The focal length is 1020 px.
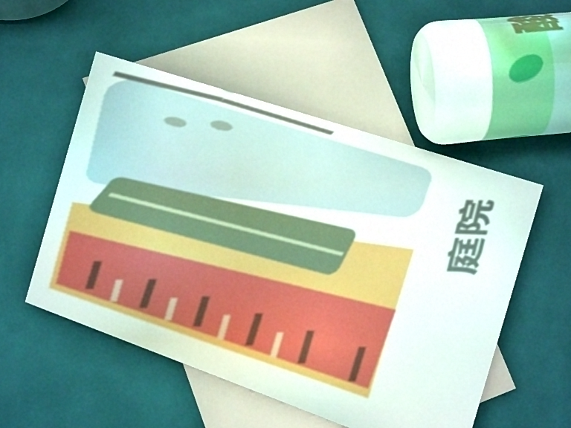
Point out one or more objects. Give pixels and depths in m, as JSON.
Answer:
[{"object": "postcard", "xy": [304, 235], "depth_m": 0.308}]

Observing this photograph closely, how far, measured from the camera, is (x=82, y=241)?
0.304 metres

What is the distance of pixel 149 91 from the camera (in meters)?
0.321

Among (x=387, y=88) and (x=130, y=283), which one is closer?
(x=130, y=283)

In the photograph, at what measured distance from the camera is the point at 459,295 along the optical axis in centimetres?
30.5

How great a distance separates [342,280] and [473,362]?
0.148ft

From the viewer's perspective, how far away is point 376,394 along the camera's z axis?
11.58 inches

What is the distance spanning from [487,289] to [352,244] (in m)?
0.043

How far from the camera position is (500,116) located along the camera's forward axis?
0.983 feet

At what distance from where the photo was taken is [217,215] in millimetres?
309

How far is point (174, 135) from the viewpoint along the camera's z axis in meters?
0.316

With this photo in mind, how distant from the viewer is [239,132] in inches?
12.52

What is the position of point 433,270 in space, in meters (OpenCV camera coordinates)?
(0.044, 0.017, 0.307)

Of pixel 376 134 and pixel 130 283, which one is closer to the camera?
pixel 130 283

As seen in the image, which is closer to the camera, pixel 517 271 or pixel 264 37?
pixel 517 271

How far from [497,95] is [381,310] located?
0.234 feet

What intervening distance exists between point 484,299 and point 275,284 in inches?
2.46

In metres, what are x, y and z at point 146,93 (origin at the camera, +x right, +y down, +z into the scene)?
(-0.043, -0.038, 0.320)
